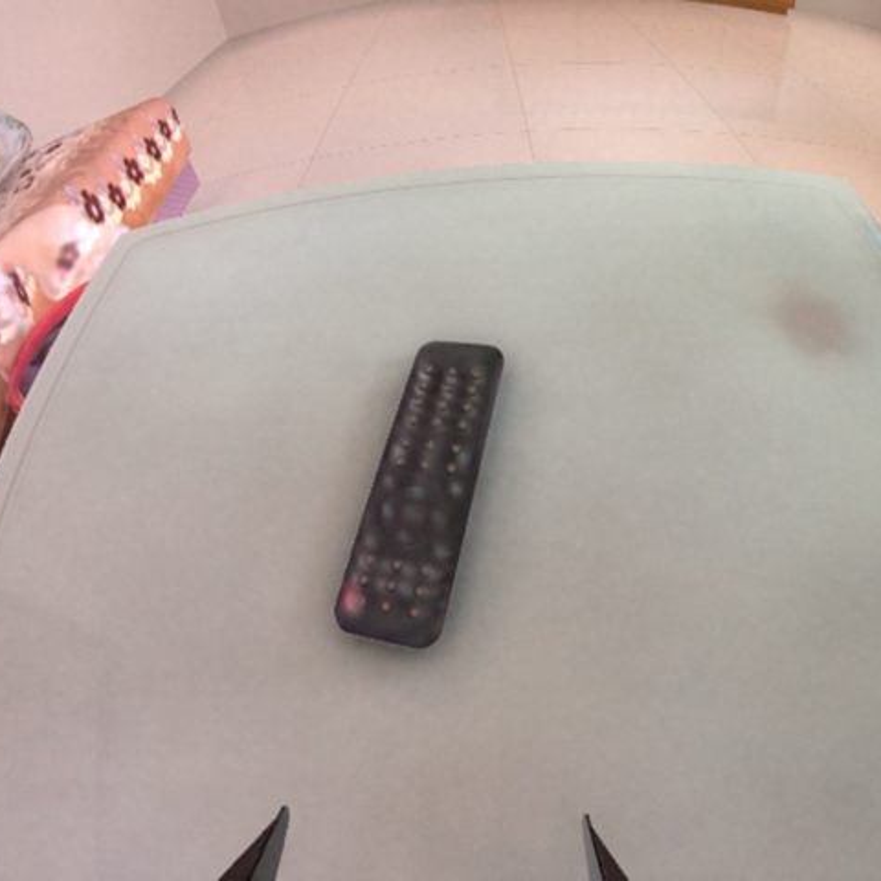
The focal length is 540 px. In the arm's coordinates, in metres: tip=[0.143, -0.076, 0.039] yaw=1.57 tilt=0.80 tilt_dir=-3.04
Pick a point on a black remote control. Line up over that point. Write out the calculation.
Black remote control: pixel (402, 549)
Going straight down, the gripper lands at: (472, 790)
Offset right in the picture ≈ -0.027 m
Offset up in the picture ≈ 0.097 m
Picture right, in the arm's axes = (cos(yaw), sin(yaw)) = (cos(1.57), sin(1.57)) = (0.001, 1.000)
Picture up, in the arm's axes = (-sin(yaw), cos(yaw)) = (-1.000, 0.001)
Move = offset right × picture right + offset up × picture up = -0.027 × (0.001, 1.000) + 0.097 × (-1.000, 0.001) = (-0.097, -0.027) m
Target = tip + move = (0.143, -0.076) + (-0.097, -0.027) = (0.046, -0.103) m
Distance to move = √((-0.097)² + (-0.027)²) = 0.101 m
Already lined up (within 0.02 m)? 0.101 ≥ 0.02, so no
